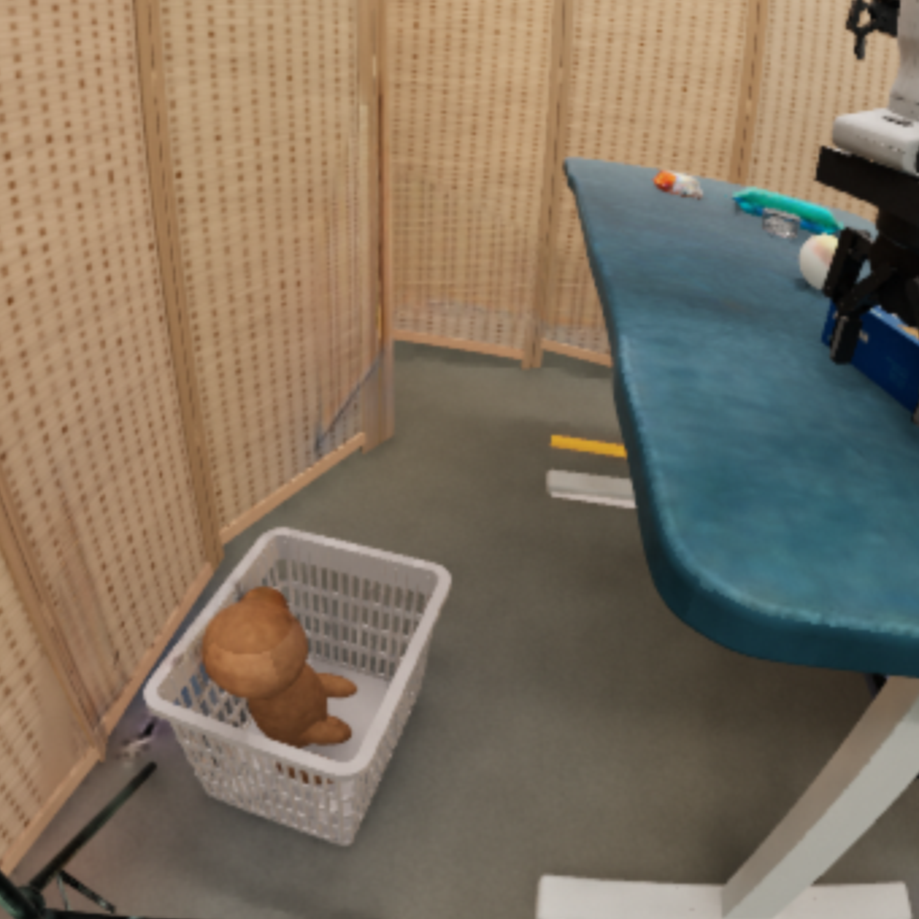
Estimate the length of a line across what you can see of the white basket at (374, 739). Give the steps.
Actual span ≈ 42.7 cm
Edges: (236, 805), (341, 541)
Span in pixels = √((341 - 236)² + (805 - 541)²) = 284 px
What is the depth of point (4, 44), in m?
0.556
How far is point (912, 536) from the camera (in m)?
0.296
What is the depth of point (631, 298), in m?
0.550
